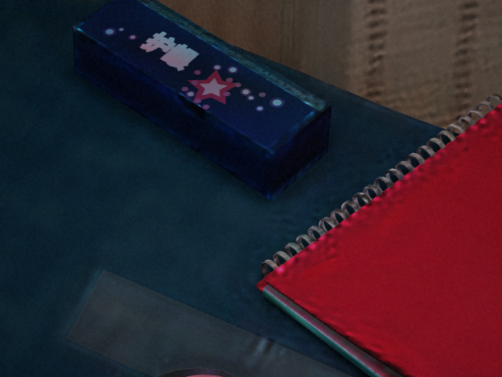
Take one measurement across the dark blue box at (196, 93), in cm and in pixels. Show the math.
Physical size ≈ 6.6 cm
Edge pixels: (170, 135), (229, 44)
Size in the image = sqrt((229 - 170)^2 + (135 - 44)^2) = 108 px
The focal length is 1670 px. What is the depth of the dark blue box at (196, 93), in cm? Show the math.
Depth = focal length * physical size / size in the image = 1670 * 6.6 / 108 = 102.1 cm
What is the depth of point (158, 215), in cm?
96.0
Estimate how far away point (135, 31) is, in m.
1.025
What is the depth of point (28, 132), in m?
1.015
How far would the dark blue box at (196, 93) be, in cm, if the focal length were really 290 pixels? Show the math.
Depth = focal length * physical size / size in the image = 290 * 6.6 / 108 = 17.7 cm
